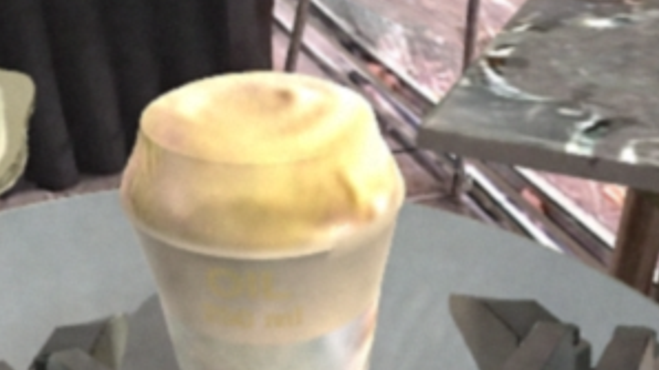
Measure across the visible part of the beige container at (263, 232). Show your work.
Physical size ≈ 6.7 cm
Endpoints: (137, 238), (395, 227)
Size in pixels = √((395 − 137)² + (238 − 227)²) = 258 px
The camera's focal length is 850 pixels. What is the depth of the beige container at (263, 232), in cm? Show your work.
Depth = focal length × physical size ÷ size in pixels = 850 × 6.7 ÷ 258 = 22.1 cm
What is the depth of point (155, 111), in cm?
22.5
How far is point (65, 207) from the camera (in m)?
0.39
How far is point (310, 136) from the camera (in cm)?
20.7
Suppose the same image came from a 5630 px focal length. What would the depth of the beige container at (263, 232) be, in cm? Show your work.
Depth = focal length × physical size ÷ size in pixels = 5630 × 6.7 ÷ 258 = 146.2 cm
